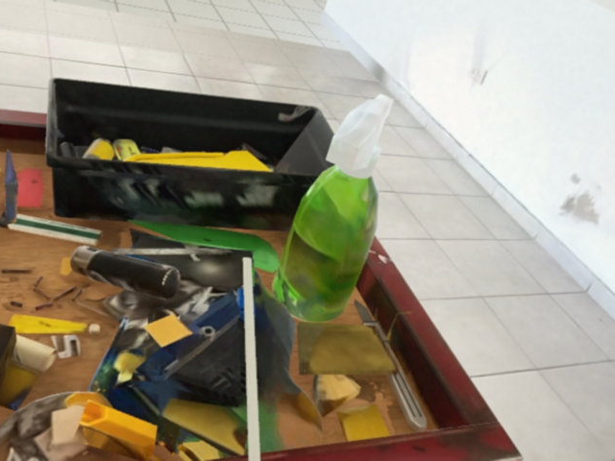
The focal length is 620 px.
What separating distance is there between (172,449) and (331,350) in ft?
0.55

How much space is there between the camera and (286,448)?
17.47 inches

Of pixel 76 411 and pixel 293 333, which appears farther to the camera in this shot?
pixel 293 333

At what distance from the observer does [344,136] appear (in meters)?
0.47

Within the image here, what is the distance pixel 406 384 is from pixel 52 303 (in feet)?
1.01

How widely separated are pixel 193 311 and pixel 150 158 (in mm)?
223

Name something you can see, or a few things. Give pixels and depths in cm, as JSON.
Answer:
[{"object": "green spray bottle", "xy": [323, 265], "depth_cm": 54.0}, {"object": "cream wedge", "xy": [327, 398], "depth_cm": 50.0}, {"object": "black torch", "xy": [170, 277], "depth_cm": 51.2}]

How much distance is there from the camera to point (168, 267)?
515 millimetres

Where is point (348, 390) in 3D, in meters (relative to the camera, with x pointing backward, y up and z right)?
(-0.513, -0.133, 0.034)

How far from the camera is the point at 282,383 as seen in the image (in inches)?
19.18

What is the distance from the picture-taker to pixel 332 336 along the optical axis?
554 mm

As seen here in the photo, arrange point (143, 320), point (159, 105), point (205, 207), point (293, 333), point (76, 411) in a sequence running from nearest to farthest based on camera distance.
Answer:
point (76, 411)
point (143, 320)
point (293, 333)
point (205, 207)
point (159, 105)

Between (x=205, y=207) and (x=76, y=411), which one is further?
(x=205, y=207)

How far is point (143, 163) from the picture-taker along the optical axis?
58.0 centimetres

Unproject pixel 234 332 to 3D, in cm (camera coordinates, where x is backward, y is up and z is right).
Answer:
(-47.8, -7.9, -5.6)

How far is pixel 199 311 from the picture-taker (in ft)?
1.68

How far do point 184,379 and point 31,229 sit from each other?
247 millimetres

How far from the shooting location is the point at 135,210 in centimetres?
61.6
